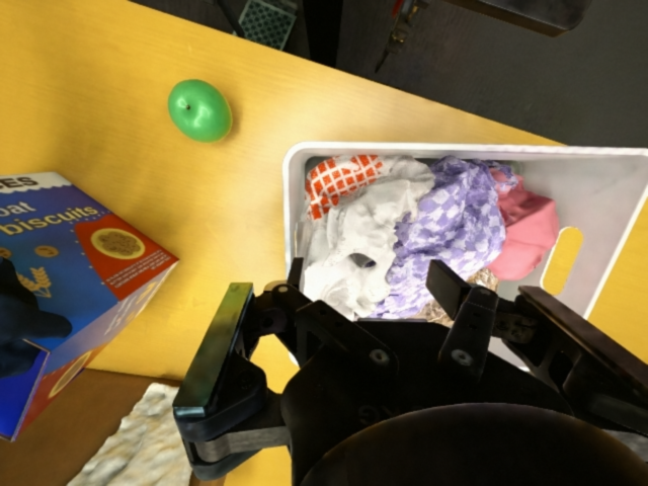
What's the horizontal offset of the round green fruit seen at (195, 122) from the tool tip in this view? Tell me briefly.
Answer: Best guess: 0.194 m left.
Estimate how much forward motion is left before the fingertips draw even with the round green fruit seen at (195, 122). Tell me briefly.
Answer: Around 0.181 m to go.
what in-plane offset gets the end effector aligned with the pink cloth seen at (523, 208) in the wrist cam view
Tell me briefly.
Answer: I'd say 0.257 m right and 0.002 m up.
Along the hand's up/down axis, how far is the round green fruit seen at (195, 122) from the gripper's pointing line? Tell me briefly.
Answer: Around 0.113 m up, I think.
